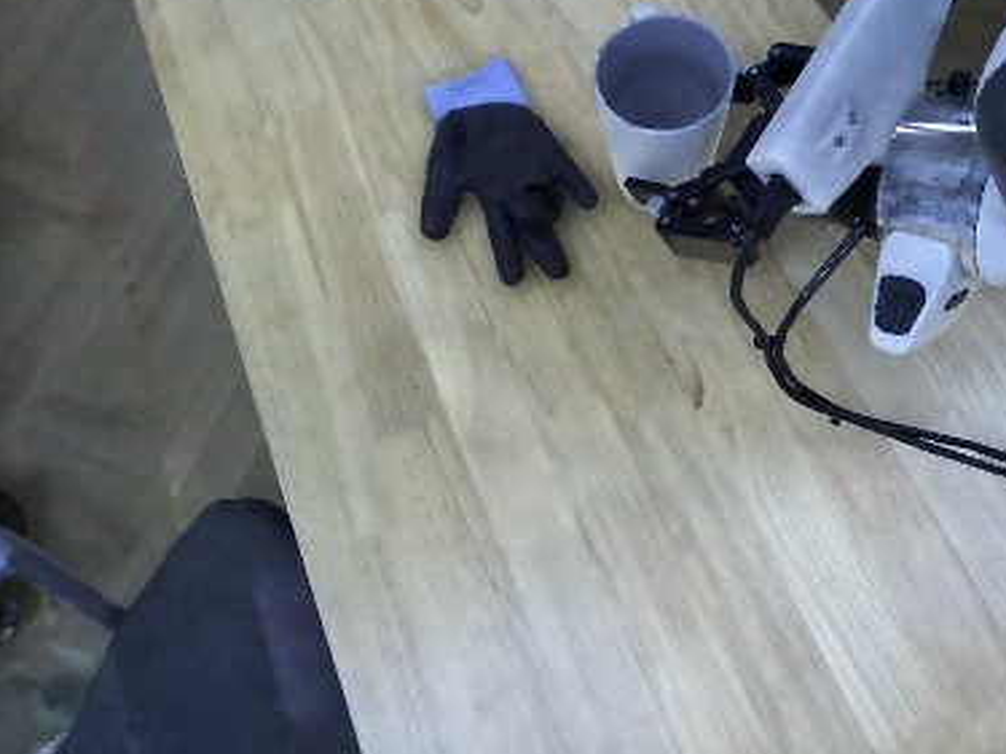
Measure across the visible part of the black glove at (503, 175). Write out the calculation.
Physical span ≈ 12.2 cm
Opposite edges: (421, 233), (557, 139)
Span in the image = √((557 - 421)² + (233 - 139)²) = 165 px
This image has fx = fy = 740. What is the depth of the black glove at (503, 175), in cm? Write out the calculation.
Depth = focal length · physical span / span in the image = 740 · 12.2 / 165 = 54.7 cm
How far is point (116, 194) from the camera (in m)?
1.389
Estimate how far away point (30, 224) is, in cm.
138.2
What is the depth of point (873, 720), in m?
0.428
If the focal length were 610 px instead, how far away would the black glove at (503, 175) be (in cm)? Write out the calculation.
Depth = focal length · physical span / span in the image = 610 · 12.2 / 165 = 45.1 cm
